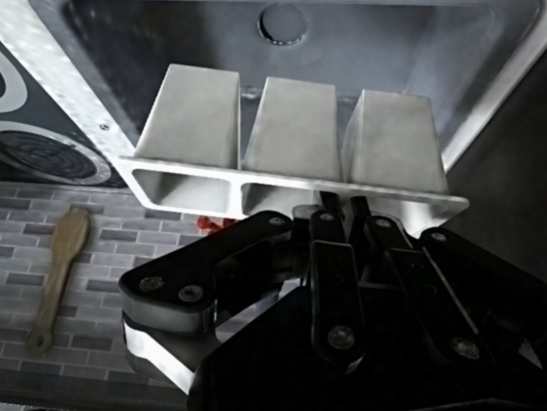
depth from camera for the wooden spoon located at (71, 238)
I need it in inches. 15.9 in
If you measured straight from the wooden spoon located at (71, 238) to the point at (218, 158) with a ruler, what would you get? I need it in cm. 33.1 cm
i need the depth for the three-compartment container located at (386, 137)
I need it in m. 0.156 m
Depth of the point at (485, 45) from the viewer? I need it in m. 0.197 m
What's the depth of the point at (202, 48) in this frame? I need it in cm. 31.3 cm
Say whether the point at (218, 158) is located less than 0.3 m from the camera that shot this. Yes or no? Yes
